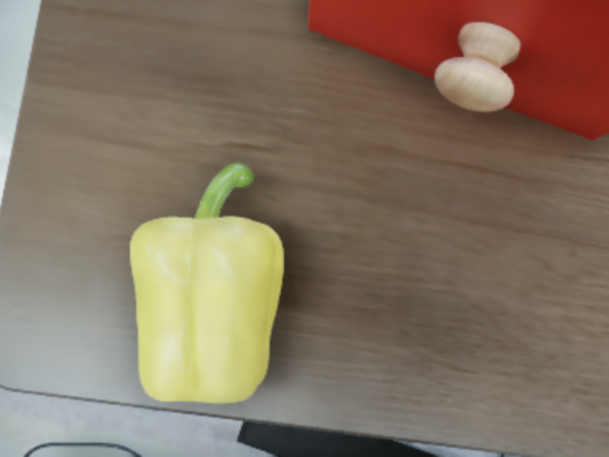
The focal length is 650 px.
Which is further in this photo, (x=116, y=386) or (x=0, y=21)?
(x=0, y=21)

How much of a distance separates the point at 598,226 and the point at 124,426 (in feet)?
2.701

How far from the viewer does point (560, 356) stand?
228mm

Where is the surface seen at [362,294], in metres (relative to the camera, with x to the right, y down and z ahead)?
(0.021, 0.023, 0.231)

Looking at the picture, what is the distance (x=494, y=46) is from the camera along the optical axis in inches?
7.28

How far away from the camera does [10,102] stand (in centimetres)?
97.7

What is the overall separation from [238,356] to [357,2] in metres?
0.115

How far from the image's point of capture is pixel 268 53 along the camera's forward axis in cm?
24.3

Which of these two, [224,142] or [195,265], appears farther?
[224,142]

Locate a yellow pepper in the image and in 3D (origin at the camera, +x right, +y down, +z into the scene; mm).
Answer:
[178, 273], at (-37, 13, 192)

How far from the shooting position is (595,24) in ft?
0.540

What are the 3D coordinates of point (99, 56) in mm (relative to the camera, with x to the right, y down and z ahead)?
(-76, -64, 243)

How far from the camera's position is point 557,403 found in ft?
0.742

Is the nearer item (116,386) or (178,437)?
(116,386)

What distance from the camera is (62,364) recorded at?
8.99 inches

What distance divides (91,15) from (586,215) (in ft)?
0.646

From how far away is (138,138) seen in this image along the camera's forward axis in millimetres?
239

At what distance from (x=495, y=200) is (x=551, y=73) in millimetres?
52
